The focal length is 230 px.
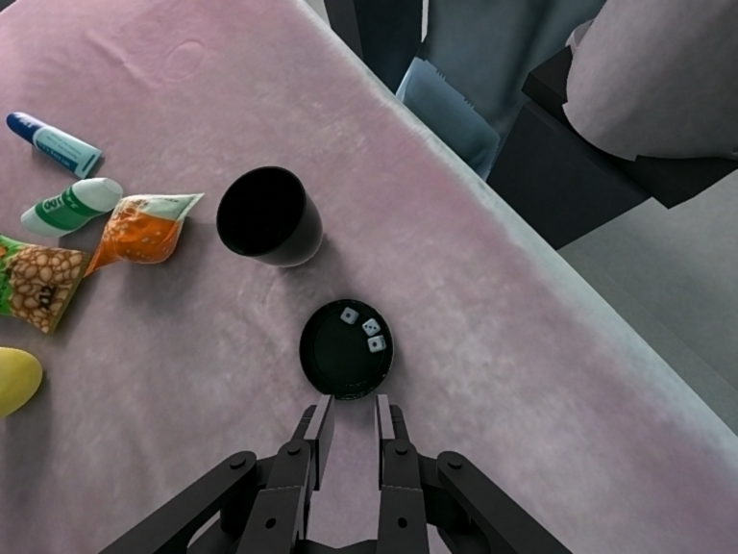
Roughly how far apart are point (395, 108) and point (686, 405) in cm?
35.1

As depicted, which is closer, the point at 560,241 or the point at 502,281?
the point at 502,281

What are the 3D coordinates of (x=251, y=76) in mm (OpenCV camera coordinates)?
(-159, -271, 315)

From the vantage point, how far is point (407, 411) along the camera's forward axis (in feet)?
0.627

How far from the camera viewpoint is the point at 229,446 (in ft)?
0.691

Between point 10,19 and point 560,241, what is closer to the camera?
point 560,241

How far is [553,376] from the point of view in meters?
0.178

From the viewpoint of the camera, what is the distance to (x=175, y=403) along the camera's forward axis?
0.229 metres

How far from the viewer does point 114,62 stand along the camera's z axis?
379 millimetres

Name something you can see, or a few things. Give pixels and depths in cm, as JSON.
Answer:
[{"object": "snack bag", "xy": [35, 268], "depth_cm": 27.3}, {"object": "toothpaste tube", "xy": [53, 141], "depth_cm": 33.0}]

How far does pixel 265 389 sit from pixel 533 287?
254mm

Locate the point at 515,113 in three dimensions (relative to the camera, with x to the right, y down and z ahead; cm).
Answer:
(23.6, -26.3, 37.5)

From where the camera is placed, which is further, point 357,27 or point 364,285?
point 357,27

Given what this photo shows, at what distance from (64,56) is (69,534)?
28.07 inches

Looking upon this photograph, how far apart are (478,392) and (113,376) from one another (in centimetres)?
36.5

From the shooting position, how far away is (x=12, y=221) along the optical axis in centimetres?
33.7

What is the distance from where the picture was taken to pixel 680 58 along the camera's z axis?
144mm

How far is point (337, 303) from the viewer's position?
0.703ft
